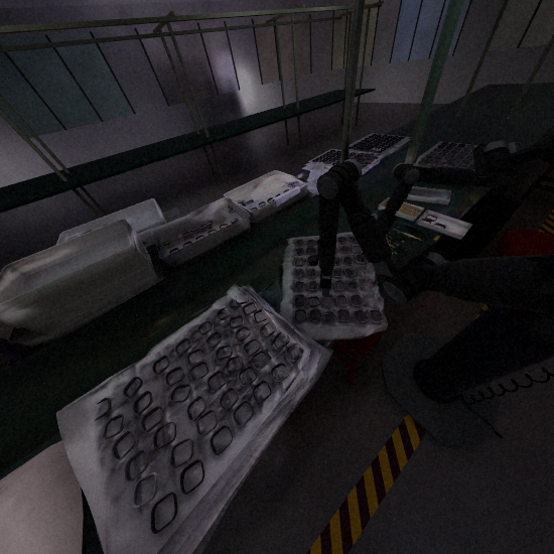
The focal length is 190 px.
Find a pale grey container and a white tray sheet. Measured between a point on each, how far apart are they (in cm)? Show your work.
Pale grey container: at (24, 299), depth ~ 71.2 cm
White tray sheet: at (357, 331), depth ~ 66.6 cm
Offset in the image plane ~ 120.8 cm
Depth offset = 71.2 - 66.6 = 4.6 cm
Straight-line distance = sqrt(offset in the image plane**2 + depth offset**2) = sqrt(120.8**2 + 4.6**2) = 120.9 cm
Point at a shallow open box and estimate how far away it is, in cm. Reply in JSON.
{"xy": [415, 195], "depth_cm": 116.2}
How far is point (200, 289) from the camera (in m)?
0.91
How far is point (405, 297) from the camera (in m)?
0.47
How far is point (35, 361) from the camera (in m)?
0.76
